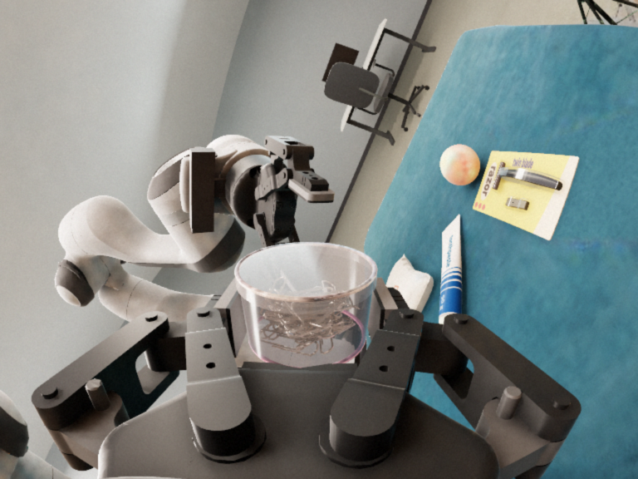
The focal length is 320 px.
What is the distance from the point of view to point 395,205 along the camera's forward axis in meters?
0.822

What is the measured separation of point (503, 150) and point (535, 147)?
0.244 ft

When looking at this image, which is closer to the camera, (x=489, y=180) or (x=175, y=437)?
(x=175, y=437)

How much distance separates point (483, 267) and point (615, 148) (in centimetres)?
22.0

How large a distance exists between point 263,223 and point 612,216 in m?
0.322

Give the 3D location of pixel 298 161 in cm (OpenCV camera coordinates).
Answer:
(-1.6, -6.1, 24.6)

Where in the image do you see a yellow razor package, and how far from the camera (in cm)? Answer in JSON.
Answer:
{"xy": [530, 180], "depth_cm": 29.5}

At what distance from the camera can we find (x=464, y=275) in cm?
40.6

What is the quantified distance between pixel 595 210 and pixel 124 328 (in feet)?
1.117

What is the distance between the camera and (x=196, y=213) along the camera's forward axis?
32.4 centimetres

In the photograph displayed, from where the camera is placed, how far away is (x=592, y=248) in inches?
8.06

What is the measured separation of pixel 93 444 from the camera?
49 mm

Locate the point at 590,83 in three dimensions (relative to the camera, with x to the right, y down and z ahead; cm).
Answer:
(29.6, -17.0, 22.7)

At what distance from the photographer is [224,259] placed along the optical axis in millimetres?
444

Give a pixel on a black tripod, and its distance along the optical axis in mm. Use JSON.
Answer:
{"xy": [594, 6], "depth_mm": 549}

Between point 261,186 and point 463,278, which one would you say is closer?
point 261,186

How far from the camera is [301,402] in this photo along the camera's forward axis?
0.213 feet

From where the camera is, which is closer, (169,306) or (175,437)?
(175,437)

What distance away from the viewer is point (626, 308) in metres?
0.153
